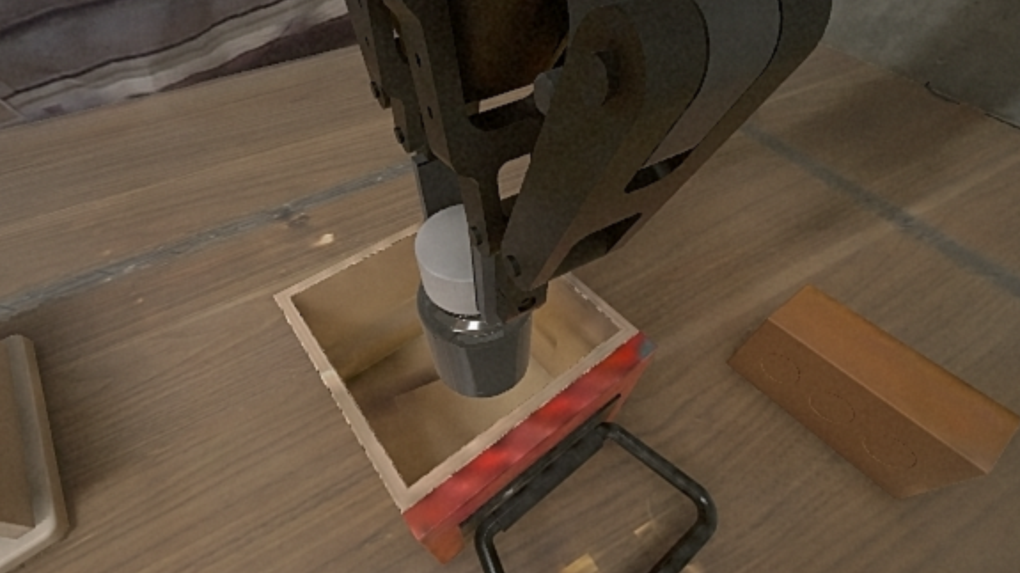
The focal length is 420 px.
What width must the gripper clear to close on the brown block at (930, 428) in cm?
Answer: 6.5
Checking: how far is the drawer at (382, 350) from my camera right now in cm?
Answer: 25.6
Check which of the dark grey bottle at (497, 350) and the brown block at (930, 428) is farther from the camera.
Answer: brown block
